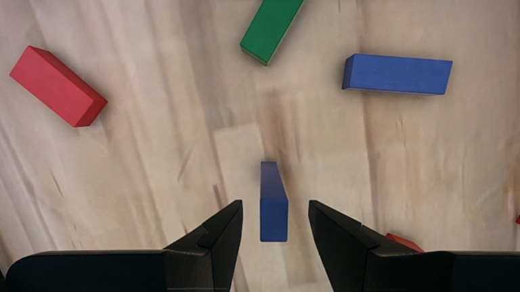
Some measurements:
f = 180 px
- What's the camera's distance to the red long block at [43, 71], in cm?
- around 14.0 cm
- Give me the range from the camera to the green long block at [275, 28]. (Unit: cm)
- around 13.3 cm
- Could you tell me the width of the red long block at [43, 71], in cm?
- around 3.4 cm
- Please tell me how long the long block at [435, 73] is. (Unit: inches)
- around 3.1 in
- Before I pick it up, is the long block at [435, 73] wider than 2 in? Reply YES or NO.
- NO
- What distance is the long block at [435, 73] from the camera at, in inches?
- around 5.4 in
